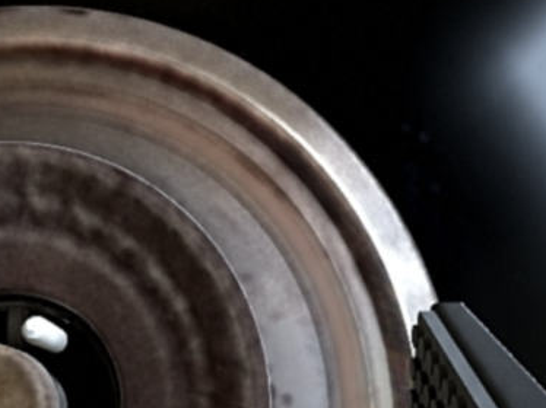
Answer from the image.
The surface at (38, 257) has a depth from the camera of 20.5 centimeters.
distance from the surface at (340, 350) to the surface at (336, 209) is roughly 3.5 centimeters
The surface at (21, 383) appears at a camera distance of 18.2 centimeters.
Looking through the camera, the surface at (336, 209) is about 22.7 centimeters away.
Relative to the camera, the surface at (100, 343) sits at a depth of 21.1 centimeters.
The surface at (349, 315) lies at a distance from the surface at (38, 257) of about 7.7 centimeters.
